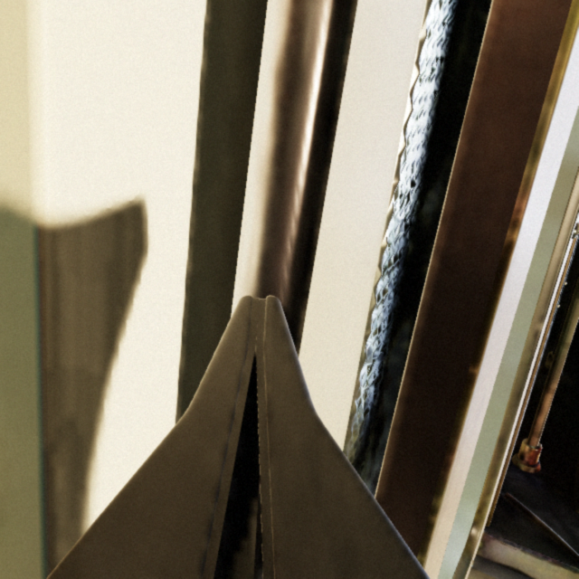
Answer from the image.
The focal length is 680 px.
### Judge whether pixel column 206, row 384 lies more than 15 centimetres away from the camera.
No.

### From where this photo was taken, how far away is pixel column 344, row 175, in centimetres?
Approximately 22.7 centimetres.

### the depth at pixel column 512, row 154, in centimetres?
About 9.4 centimetres from the camera.

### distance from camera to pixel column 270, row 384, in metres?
0.085 metres from the camera.

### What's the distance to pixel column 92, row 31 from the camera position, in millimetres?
Maybe 106 millimetres.

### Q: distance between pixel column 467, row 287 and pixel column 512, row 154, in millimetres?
About 21 millimetres.

